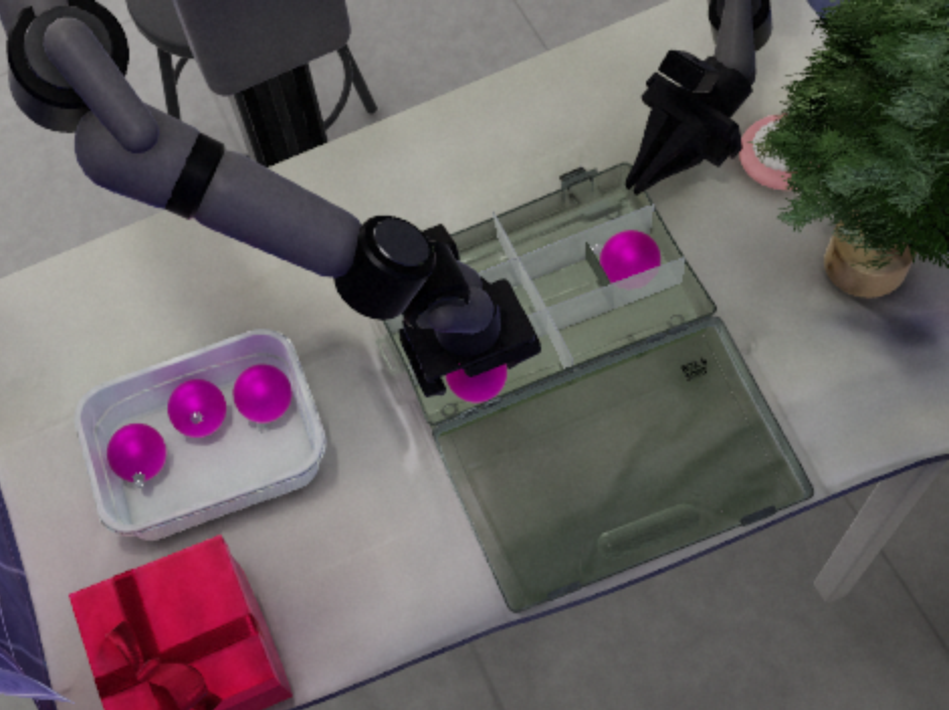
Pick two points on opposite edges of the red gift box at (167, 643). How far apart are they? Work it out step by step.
Real size ~ 14.6 cm
Endpoints: (93, 672), (252, 611)
Apparent size = sqrt((252 - 93)**2 + (672 - 611)**2) = 170 px
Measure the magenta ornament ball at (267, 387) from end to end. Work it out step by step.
Real size ~ 5.6 cm
Endpoints: (242, 413), (282, 373)
Apparent size = sqrt((282 - 242)**2 + (413 - 373)**2) = 57 px
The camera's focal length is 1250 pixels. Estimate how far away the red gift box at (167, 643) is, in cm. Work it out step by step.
Distance from the camera = focal length * real size / apparent size = 1250 * 14.6 / 170 = 107.4 cm
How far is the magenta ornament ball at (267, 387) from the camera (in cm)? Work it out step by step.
Distance from the camera = focal length * real size / apparent size = 1250 * 5.6 / 57 = 122.8 cm
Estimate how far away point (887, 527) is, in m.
1.516
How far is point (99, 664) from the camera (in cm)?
107.1
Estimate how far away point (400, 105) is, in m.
2.336
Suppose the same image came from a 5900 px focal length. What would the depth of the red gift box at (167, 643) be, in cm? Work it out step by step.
Distance from the camera = focal length * real size / apparent size = 5900 * 14.6 / 170 = 506.7 cm
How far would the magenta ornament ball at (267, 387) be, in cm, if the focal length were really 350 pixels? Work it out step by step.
Distance from the camera = focal length * real size / apparent size = 350 * 5.6 / 57 = 34.4 cm
